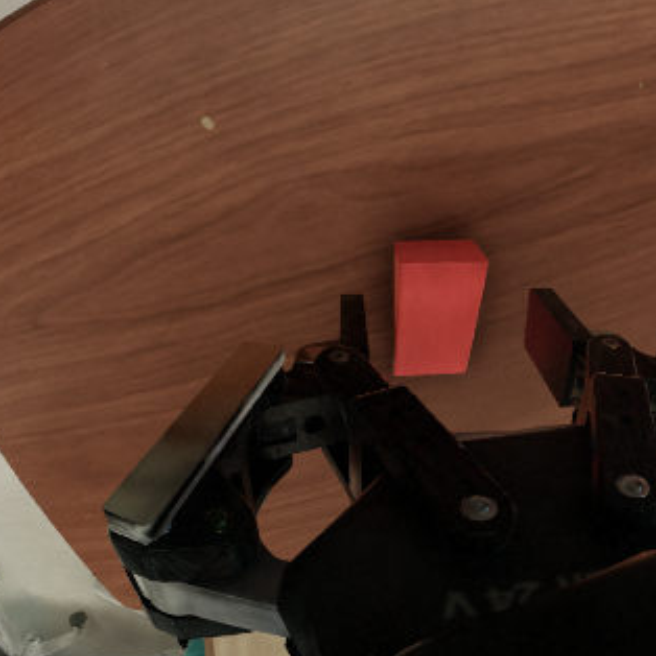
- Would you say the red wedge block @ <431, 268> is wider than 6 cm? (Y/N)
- N
